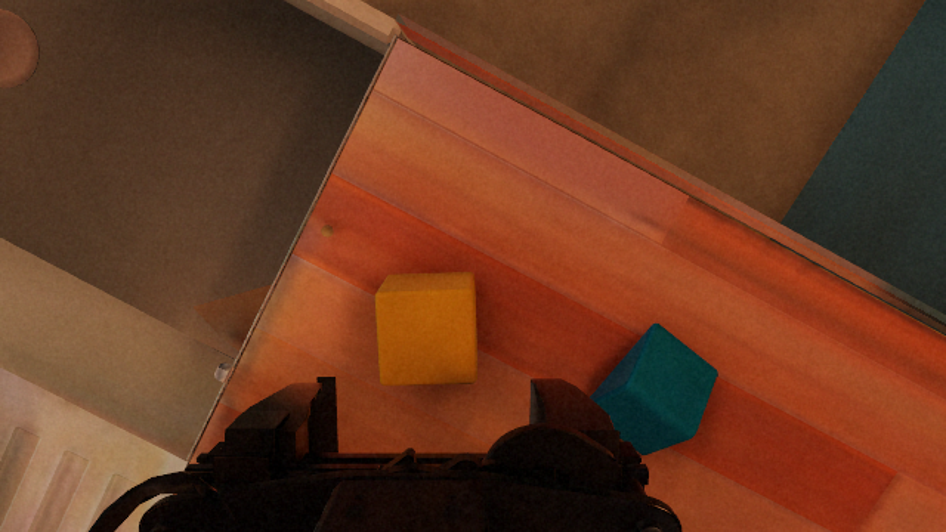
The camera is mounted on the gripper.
The horizontal and vertical correction to target the point at (x=900, y=350) is 158 mm to the right and 9 mm up.
With respect to the gripper tips, the lateral displacement of the point at (x=553, y=302) is 39 mm to the right.
Relative to where the gripper currently aims, the point at (x=806, y=327) lies 125 mm to the right and 17 mm up.
The blue block at (x=637, y=395) is positioned to the gripper's right.
